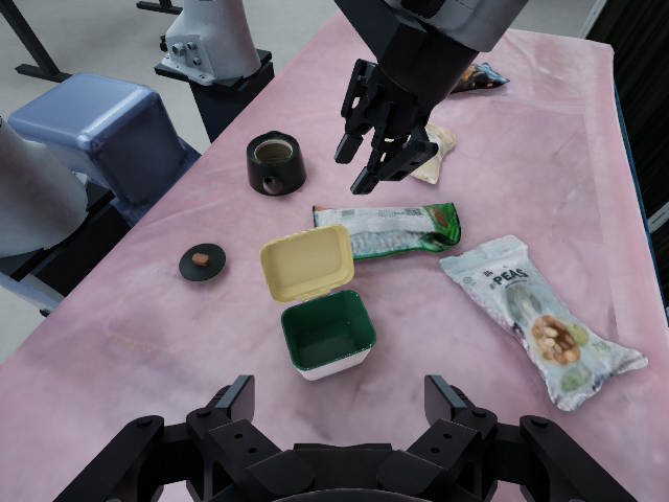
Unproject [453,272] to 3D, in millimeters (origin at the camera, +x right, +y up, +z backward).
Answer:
(156, -28, -429)

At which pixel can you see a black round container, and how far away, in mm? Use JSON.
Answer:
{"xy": [280, 177], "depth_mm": 490}

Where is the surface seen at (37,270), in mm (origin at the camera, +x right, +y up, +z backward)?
(-401, -26, -440)

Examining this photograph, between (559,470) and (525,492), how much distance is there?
1.18 inches

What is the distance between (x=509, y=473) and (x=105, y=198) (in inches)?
23.26

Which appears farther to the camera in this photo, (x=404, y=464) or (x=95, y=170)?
(x=95, y=170)

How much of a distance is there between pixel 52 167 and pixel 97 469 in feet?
1.676

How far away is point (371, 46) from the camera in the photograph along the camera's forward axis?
8.74 inches

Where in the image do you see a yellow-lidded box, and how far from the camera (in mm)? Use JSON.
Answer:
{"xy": [325, 327], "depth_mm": 389}

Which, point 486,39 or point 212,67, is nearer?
point 486,39

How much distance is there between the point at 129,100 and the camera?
0.625 metres

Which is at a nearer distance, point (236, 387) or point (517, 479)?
point (517, 479)

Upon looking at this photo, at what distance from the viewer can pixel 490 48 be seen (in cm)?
25.0

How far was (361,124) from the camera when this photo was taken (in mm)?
363

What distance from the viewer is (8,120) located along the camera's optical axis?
594mm

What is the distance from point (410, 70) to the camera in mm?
258

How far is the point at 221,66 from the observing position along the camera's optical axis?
2.232ft

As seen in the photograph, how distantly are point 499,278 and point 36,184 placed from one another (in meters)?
0.590

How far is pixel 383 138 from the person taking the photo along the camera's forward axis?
31.1 cm
